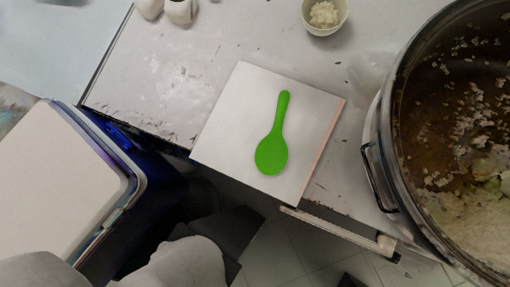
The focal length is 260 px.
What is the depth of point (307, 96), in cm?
60.9
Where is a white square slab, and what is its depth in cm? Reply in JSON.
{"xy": [253, 94], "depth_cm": 62.5}
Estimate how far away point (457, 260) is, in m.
0.339
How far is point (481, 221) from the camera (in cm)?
49.2
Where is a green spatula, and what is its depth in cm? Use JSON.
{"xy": [269, 157], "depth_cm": 59.2}
